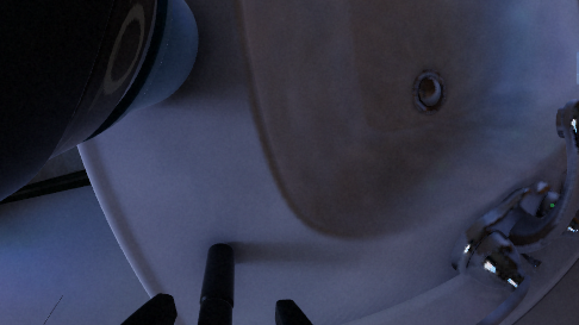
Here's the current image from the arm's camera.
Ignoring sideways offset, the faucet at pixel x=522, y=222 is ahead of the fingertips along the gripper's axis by 37 mm.
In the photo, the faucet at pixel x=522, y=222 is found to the right of the gripper.
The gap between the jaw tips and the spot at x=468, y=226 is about 195 mm.
